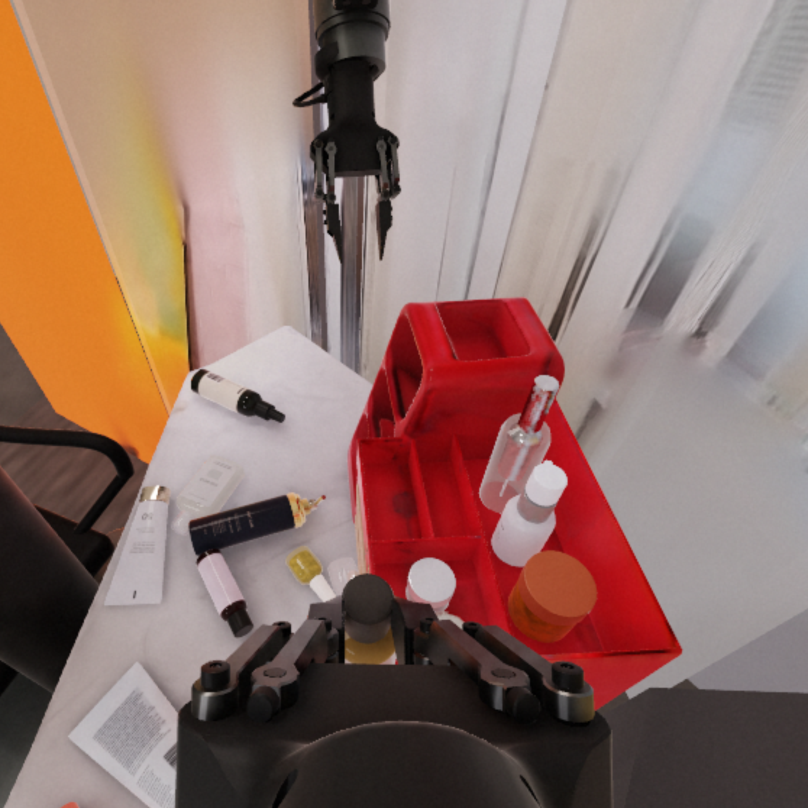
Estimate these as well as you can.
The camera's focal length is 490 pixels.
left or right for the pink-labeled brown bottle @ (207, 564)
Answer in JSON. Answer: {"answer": "left"}
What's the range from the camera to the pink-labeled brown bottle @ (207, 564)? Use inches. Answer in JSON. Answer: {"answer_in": 21.3}
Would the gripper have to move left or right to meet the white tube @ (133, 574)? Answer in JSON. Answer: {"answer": "left"}
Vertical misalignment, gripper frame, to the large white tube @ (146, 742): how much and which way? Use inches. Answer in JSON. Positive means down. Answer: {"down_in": 7.4}
